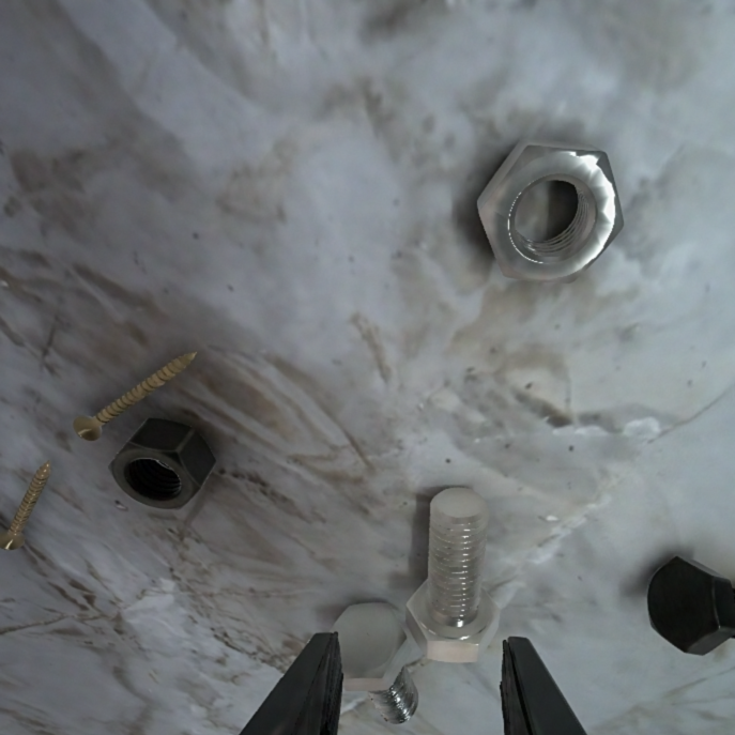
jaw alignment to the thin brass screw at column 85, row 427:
0.087 m to the left, 0.026 m up
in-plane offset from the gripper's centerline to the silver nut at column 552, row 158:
0.019 m to the right, 0.086 m up
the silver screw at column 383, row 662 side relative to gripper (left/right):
left
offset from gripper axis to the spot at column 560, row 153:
0.020 m to the right, 0.087 m up
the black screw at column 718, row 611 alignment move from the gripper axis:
0.074 m to the right, 0.017 m down
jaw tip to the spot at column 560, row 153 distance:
0.093 m
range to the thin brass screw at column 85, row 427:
0.128 m
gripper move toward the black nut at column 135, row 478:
0.075 m to the left, 0.013 m up, 0.039 m forward
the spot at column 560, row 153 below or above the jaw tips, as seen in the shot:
above
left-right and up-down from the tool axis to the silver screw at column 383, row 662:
0.012 m to the left, 0.047 m down
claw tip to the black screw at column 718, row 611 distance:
0.082 m
